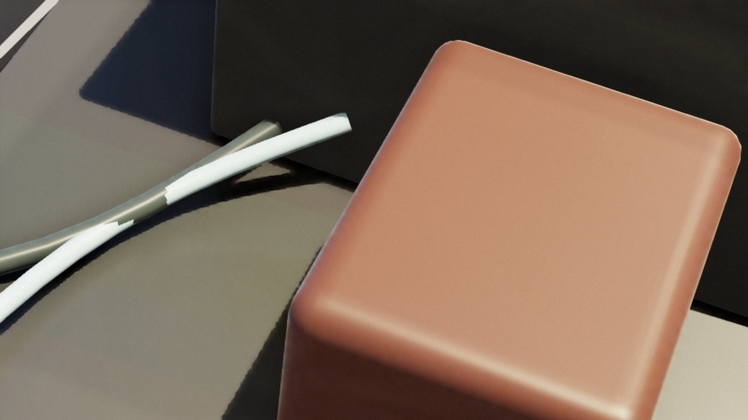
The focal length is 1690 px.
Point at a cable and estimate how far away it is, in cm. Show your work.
Position in the image: (296, 138)
Opposite edges: (167, 192), (348, 119)
Size in the image = sqrt((348 - 167)^2 + (192 - 119)^2) = 195 px
Actual size ≈ 5.1 cm
Distance from the camera = focal length * actual size / size in the image = 1690 * 5.1 / 195 = 44.2 cm
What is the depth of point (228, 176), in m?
0.440
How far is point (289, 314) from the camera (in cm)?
32.8
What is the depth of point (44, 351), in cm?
40.8
